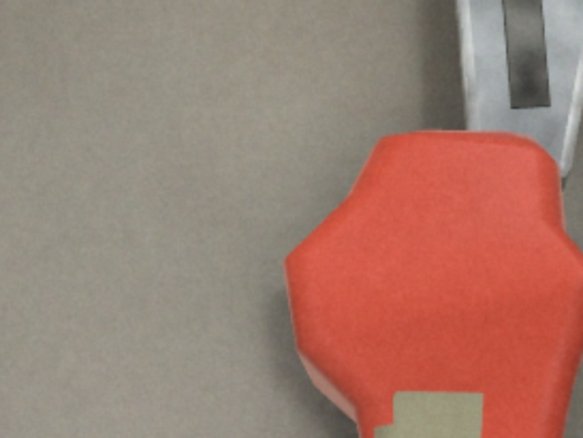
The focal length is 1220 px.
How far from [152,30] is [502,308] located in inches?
2.60

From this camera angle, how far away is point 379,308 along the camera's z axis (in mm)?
112

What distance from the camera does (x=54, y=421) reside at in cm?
14.0

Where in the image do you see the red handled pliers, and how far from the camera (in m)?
(479,272), 0.112 m

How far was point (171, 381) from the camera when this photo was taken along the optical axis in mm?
141

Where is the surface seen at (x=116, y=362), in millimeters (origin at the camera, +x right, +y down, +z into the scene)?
(-20, 16, 142)

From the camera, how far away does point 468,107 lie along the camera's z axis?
12.8 cm

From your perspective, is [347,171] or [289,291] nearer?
[289,291]

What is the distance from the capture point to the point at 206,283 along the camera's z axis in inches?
5.70

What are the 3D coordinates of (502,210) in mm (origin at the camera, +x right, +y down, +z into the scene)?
(20, -1, 116)

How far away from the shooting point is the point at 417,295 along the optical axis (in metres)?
0.112

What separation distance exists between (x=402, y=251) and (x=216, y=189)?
0.134 ft

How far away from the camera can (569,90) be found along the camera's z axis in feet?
0.415

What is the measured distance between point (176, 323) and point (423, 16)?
49 mm

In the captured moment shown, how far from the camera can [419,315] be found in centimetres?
11.2
